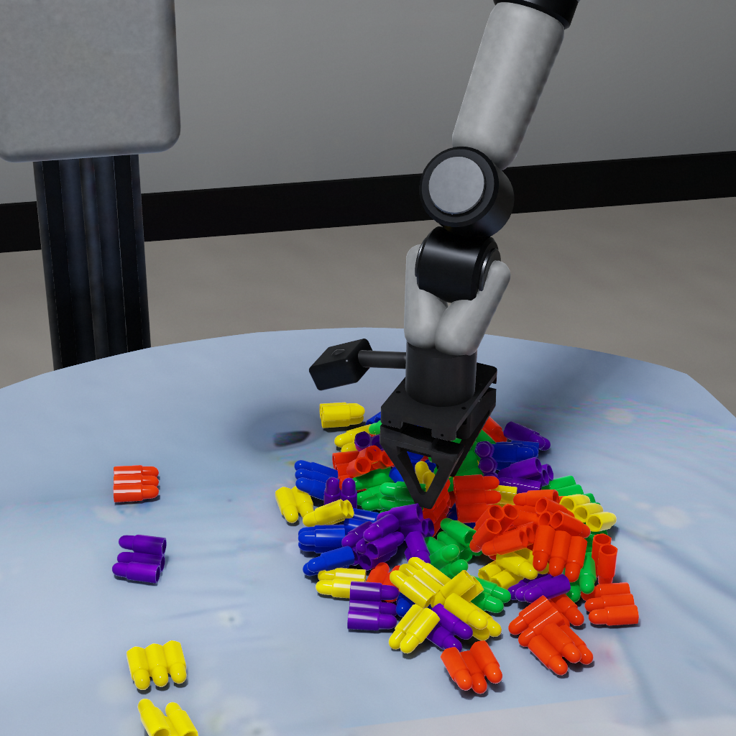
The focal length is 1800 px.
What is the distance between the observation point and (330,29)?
3.297 meters

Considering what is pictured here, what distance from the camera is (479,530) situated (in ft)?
4.817

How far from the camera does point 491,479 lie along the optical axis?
153.2 centimetres

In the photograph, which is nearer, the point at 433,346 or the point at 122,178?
the point at 433,346

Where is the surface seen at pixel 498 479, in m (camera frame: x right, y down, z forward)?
(0.111, 0.095, 1.536)

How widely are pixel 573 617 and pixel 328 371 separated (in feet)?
0.920

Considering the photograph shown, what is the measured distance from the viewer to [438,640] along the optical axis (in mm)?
1402

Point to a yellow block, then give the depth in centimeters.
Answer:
[301,503], 154.2 centimeters

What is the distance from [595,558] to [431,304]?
250 mm

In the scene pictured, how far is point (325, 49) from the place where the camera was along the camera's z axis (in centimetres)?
331.7

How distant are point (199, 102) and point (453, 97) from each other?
0.483m

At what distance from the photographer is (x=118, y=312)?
1.841 m

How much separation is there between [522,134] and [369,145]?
205.1 centimetres

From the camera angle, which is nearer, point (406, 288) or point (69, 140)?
point (406, 288)

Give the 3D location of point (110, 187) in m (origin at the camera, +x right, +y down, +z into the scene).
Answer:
(-0.252, -0.177, 1.764)

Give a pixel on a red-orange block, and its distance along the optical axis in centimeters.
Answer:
(461, 664), 136.3 centimeters

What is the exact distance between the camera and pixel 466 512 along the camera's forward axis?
4.963ft

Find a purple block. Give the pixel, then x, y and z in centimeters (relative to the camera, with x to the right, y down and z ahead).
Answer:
(144, 545), at (-18.3, 14.6, 147.5)

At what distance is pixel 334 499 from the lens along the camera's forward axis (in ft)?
5.032
